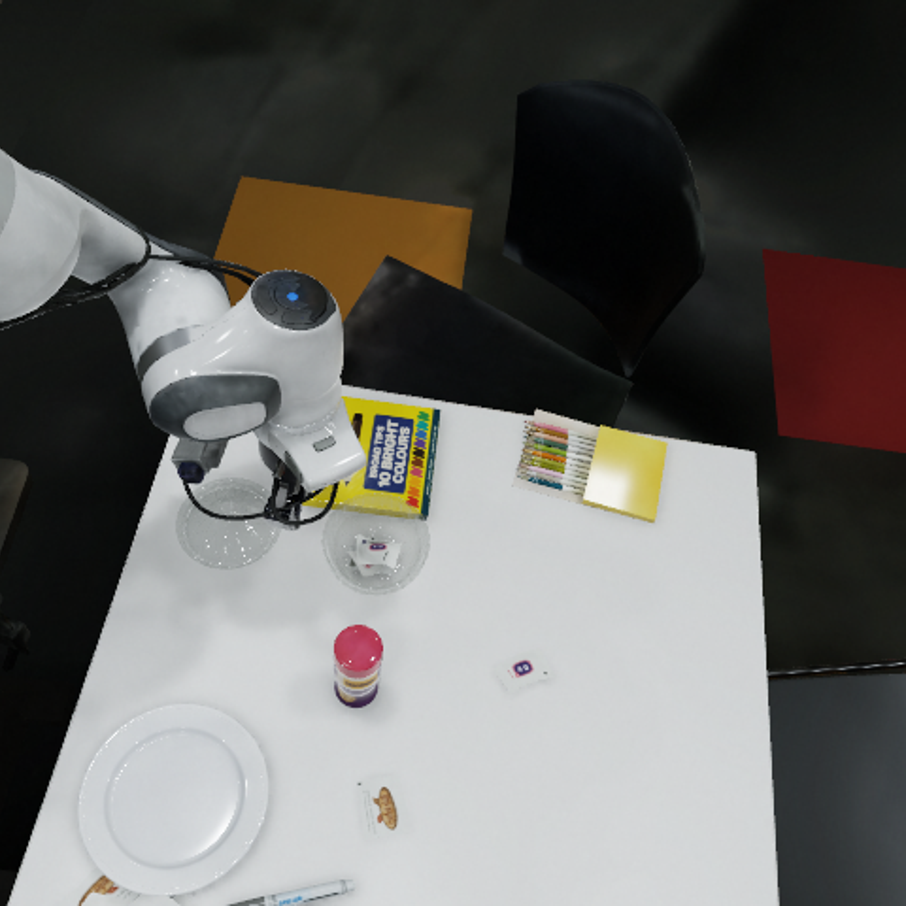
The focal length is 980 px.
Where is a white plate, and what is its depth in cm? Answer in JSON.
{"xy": [163, 797], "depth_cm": 100.7}
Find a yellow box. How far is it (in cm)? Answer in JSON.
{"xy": [618, 470], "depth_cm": 126.1}
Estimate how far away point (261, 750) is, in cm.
104.3
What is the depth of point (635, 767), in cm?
106.6
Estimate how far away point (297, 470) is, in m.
0.91
